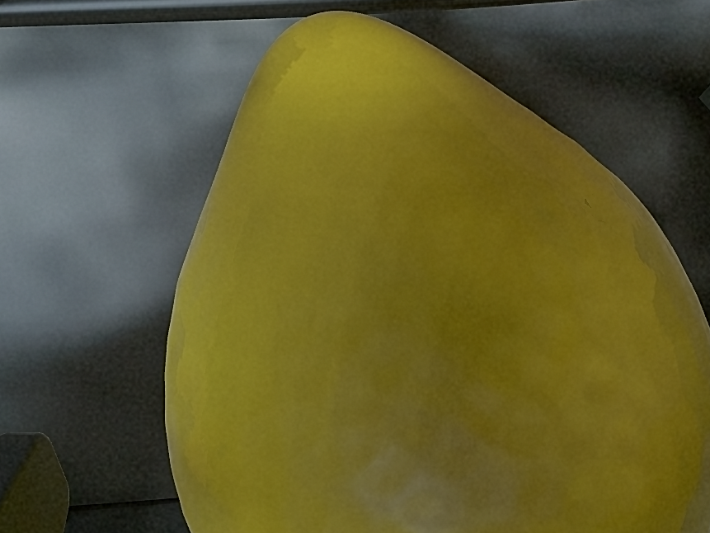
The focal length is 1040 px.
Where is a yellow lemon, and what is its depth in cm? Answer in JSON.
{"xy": [492, 482], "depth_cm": 8.9}
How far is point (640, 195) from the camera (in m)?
0.144
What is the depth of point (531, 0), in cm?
13.2
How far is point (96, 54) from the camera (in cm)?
13.1
